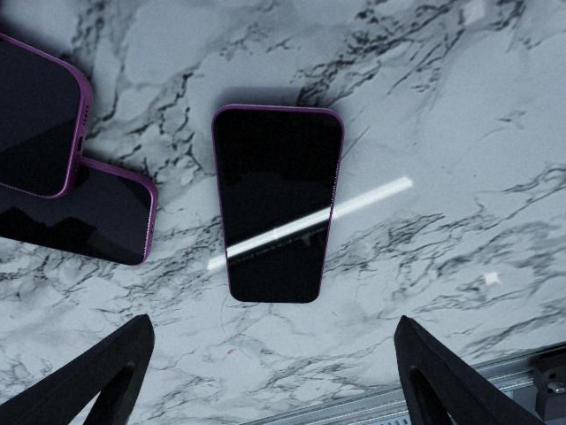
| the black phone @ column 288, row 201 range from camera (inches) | 6 |
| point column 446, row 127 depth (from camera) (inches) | 5 |
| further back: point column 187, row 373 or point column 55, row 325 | point column 187, row 373 |
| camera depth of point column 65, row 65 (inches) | 5 |
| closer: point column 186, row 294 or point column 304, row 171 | point column 304, row 171 |
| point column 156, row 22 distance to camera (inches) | 4 |
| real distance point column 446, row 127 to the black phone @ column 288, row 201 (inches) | 4 |
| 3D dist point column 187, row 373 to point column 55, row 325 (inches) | 5 |
